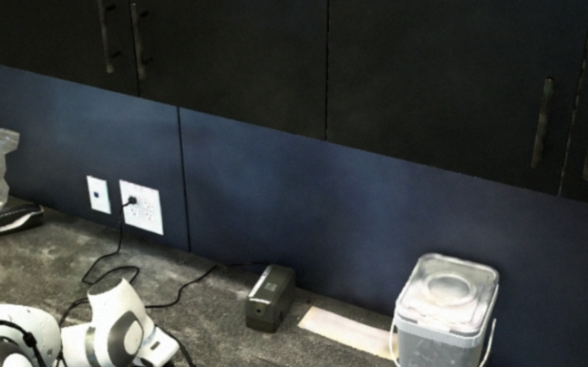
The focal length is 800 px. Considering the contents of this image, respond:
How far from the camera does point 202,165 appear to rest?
211.9cm

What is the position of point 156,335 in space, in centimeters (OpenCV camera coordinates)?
(-27.0, 29.9, 157.7)

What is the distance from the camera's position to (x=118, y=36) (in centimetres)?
161.4

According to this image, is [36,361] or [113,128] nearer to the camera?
[36,361]

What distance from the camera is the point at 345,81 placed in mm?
1417

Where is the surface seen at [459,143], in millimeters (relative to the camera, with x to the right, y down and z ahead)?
(285, -69, 1368)

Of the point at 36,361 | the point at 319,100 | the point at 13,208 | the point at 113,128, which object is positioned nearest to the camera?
the point at 36,361

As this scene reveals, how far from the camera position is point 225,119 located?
79.07 inches

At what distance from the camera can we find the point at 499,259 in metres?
1.825

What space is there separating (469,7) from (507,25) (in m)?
0.064

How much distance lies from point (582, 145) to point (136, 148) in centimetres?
129.9

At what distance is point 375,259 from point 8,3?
1039mm

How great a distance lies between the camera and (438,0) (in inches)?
49.83

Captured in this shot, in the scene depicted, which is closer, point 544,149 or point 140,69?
point 544,149

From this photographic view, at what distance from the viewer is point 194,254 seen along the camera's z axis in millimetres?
2299

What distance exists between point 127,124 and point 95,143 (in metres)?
0.153

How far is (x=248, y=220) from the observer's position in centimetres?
213.7
